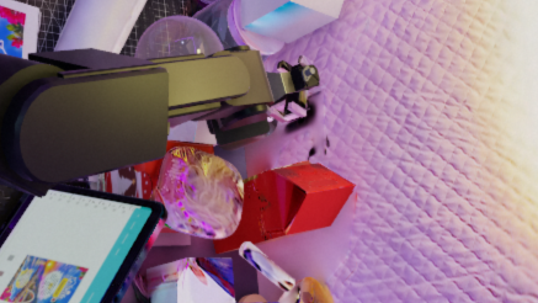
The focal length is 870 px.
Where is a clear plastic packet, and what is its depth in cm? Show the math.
Location: (214, 186)
Opposite edges: (189, 235), (209, 154)
Span in pixels = √((209 - 189)² + (235 - 154)²) = 83 px
Physical span ≈ 10.6 cm
Depth = focal length × physical span / span in pixels = 870 × 10.6 / 83 = 111.1 cm
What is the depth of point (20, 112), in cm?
62.3
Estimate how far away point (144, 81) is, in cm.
72.1
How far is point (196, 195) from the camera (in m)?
1.05
